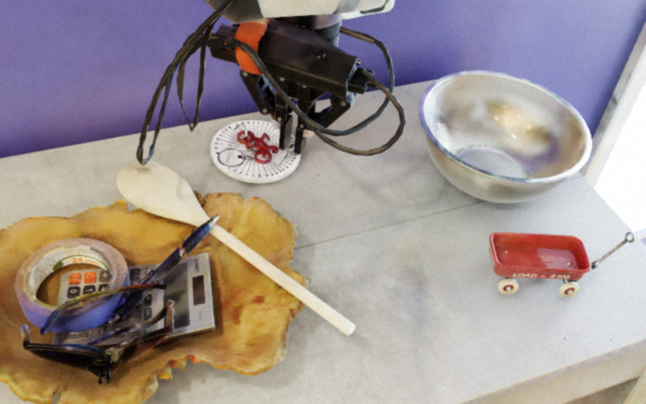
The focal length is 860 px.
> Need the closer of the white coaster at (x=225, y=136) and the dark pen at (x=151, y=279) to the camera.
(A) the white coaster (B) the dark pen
(B)
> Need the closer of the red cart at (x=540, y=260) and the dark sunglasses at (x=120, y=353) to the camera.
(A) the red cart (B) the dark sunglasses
(B)
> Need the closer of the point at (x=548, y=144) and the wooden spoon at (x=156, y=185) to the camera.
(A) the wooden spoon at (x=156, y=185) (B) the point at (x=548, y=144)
(A)
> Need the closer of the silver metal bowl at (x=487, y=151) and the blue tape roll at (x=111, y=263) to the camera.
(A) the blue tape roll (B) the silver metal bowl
(A)
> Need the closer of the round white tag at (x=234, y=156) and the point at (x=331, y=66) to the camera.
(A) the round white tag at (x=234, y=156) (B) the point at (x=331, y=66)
(B)
